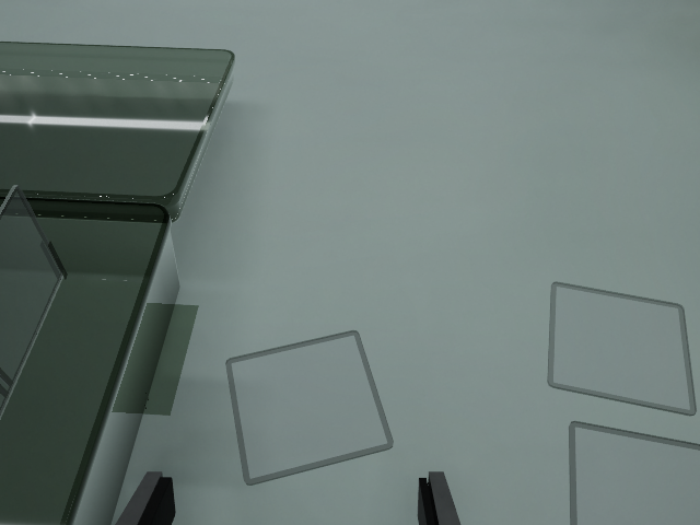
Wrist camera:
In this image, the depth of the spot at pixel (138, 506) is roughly 151 mm.
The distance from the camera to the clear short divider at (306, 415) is 213 mm.
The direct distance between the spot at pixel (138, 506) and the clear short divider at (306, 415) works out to 72 mm.
